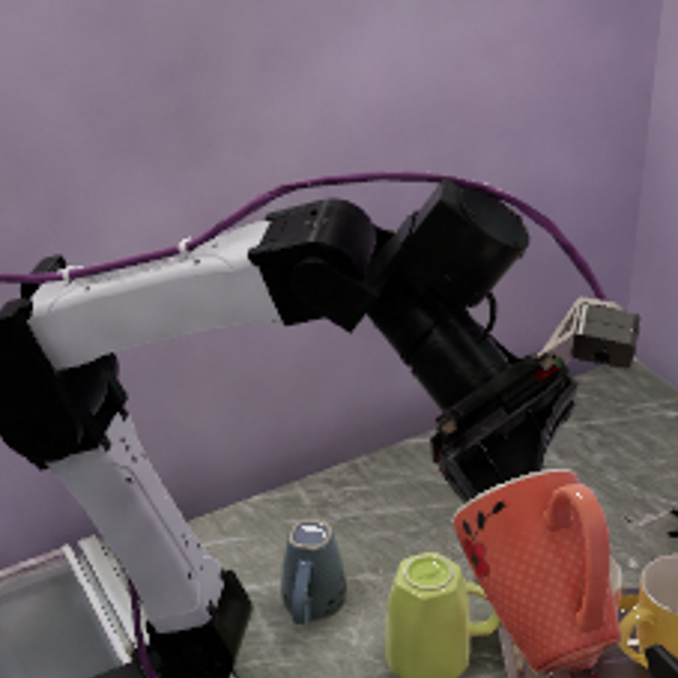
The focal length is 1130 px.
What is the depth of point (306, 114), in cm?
120.1
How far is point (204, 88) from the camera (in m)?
1.132
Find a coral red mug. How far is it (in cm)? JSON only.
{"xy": [542, 583], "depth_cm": 64.7}
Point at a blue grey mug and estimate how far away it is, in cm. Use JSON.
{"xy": [309, 601], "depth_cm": 115.2}
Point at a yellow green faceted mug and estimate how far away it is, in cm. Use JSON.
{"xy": [431, 595], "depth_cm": 104.8}
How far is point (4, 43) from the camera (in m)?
1.019
